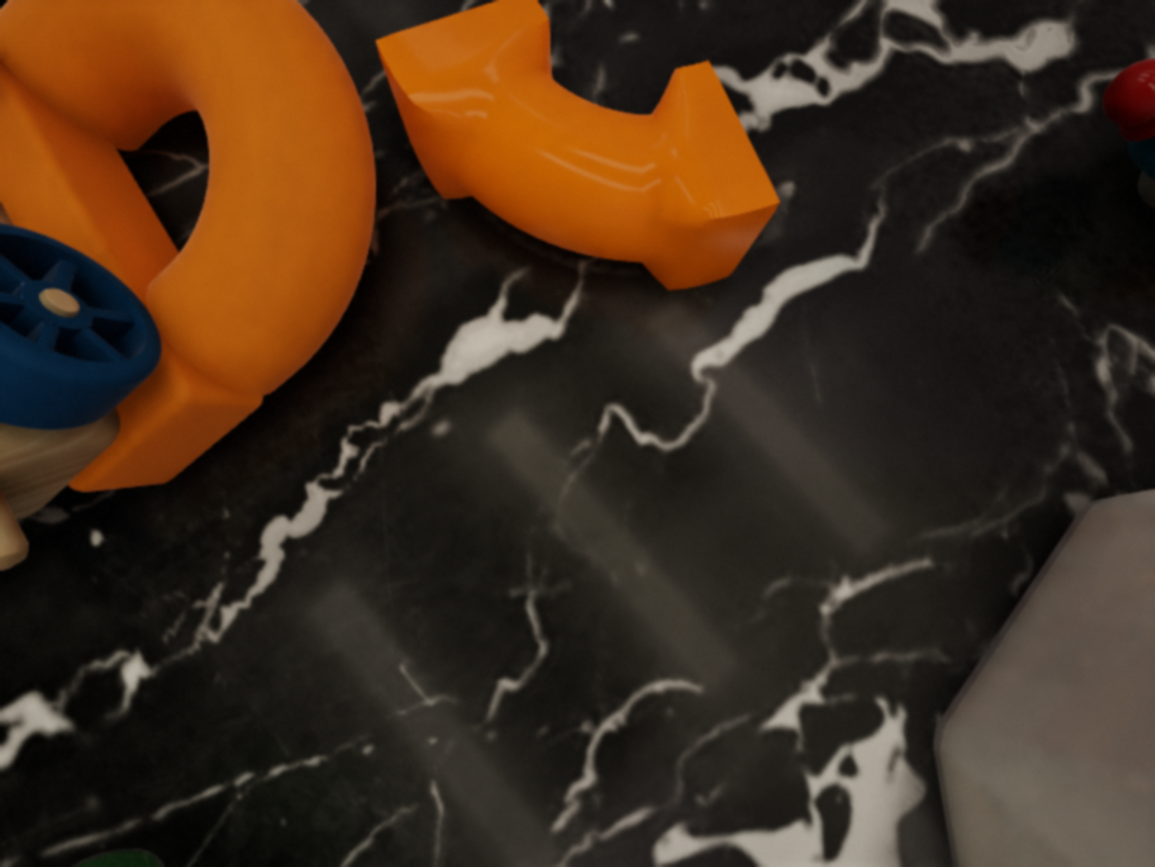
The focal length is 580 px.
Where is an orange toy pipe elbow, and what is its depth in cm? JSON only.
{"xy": [503, 136], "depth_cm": 10.9}
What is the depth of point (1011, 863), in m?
0.10
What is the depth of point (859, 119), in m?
0.15
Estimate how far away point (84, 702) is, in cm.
11.5
